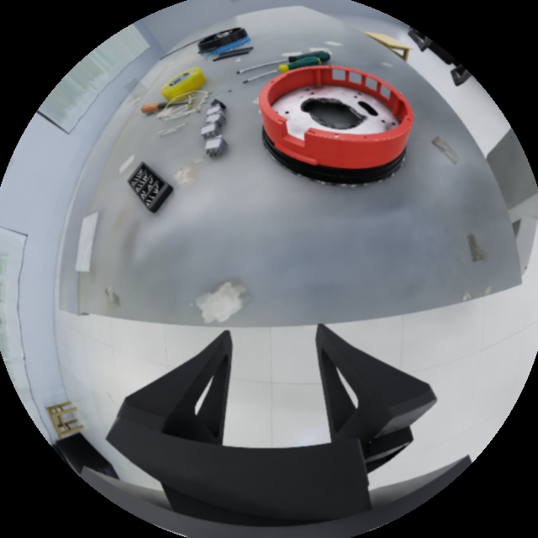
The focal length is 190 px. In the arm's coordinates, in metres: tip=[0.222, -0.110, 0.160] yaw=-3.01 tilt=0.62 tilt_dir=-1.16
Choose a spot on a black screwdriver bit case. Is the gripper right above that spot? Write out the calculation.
Black screwdriver bit case: at (150, 190)
Going straight down, the gripper lands at: (291, 317)
Error right in the picture ≈ -0.232 m
Error up in the picture ≈ 0.212 m
Picture right, in the arm's axes = (cos(yaw), sin(yaw)) = (cos(-3.01), sin(-3.01)) = (-0.991, -0.131)
Picture up, in the arm's axes = (-sin(yaw), cos(yaw)) = (0.131, -0.991)
Move = error right × picture right + error up × picture up = -0.232 × (-0.991, -0.131) + 0.212 × (0.131, -0.991) = (0.258, -0.180) m
New position = tip + move = (0.222, -0.110) + (0.258, -0.180) = (0.480, -0.290) m
Distance to move = √(0.258² + (-0.180)²) = 0.315 m
Lined up (within 0.02 m)? 0.315 ≥ 0.02, so no
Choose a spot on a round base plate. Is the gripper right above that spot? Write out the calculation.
Round base plate: at (299, 136)
Going straight down, the gripper lands at: (291, 317)
Error right in the picture ≈ 0.030 m
Error up in the picture ≈ 0.230 m
Picture right, in the arm's axes = (cos(yaw), sin(yaw)) = (cos(-3.01), sin(-3.01)) = (-0.991, -0.131)
Picture up, in the arm's axes = (-sin(yaw), cos(yaw)) = (0.131, -0.991)
Move = error right × picture right + error up × picture up = 0.030 × (-0.991, -0.131) + 0.230 × (0.131, -0.991) = (0.000, -0.232) m
New position = tip + move = (0.222, -0.110) + (0.000, -0.232) = (0.222, -0.342) m
Distance to move = √(0.000² + (-0.232)²) = 0.232 m
Lined up (within 0.02 m)? 0.232 ≥ 0.02, so no
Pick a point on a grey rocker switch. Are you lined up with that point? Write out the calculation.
Grey rocker switch: at (220, 145)
Going straight down, the gripper lands at: (291, 317)
Error right in the picture ≈ -0.092 m
Error up in the picture ≈ 0.260 m
Picture right, in the arm's axes = (cos(yaw), sin(yaw)) = (cos(-3.01), sin(-3.01)) = (-0.991, -0.131)
Picture up, in the arm's axes = (-sin(yaw), cos(yaw)) = (0.131, -0.991)
Move = error right × picture right + error up × picture up = -0.092 × (-0.991, -0.131) + 0.260 × (0.131, -0.991) = (0.125, -0.246) m
New position = tip + move = (0.222, -0.110) + (0.125, -0.246) = (0.347, -0.356) m
Distance to move = √(0.125² + (-0.246)²) = 0.276 m
Lined up (within 0.02 m)? 0.276 ≥ 0.02, so no
